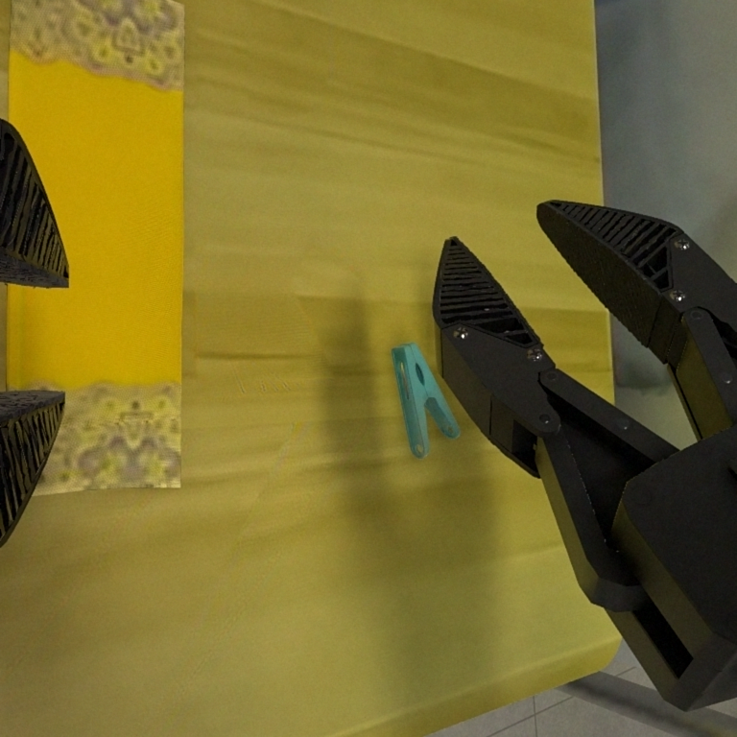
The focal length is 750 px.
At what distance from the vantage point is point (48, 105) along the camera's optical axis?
29.1cm

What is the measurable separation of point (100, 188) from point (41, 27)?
2.53 inches

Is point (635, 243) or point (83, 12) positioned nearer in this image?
point (635, 243)

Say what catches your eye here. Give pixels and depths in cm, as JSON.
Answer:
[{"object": "teal clothes clip", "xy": [410, 377], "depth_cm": 37.5}]

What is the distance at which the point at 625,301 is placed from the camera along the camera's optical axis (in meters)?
0.262

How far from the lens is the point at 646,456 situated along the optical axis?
0.206 m

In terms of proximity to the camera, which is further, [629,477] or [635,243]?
[635,243]

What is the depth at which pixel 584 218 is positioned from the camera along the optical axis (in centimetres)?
27.3

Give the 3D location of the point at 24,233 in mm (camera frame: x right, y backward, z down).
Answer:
(-71, -154, -28)

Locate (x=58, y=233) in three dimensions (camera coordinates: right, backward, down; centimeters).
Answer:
(-7.3, -17.5, -3.2)

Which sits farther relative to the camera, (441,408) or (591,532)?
(441,408)

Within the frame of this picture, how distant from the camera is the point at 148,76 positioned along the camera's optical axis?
31.5 centimetres

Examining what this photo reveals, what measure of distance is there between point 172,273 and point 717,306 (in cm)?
21.1

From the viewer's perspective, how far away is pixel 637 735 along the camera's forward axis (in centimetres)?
165.8

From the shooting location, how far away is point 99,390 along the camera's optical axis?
297 mm

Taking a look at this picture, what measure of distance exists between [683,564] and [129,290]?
231 mm

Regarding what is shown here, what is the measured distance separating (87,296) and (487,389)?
167mm

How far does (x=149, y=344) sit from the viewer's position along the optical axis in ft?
1.017
